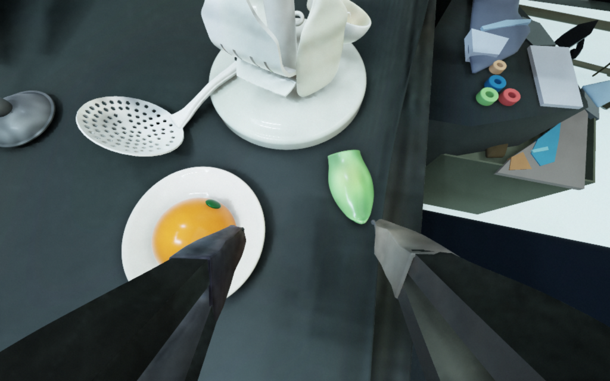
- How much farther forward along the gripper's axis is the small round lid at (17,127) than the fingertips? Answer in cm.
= 10.7
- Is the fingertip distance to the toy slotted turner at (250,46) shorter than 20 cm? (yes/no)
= yes
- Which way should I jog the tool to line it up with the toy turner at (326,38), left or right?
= right
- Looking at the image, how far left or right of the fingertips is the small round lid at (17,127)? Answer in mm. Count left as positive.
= 238
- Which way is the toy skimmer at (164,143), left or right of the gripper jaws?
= left
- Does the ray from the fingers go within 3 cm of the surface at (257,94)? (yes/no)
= no
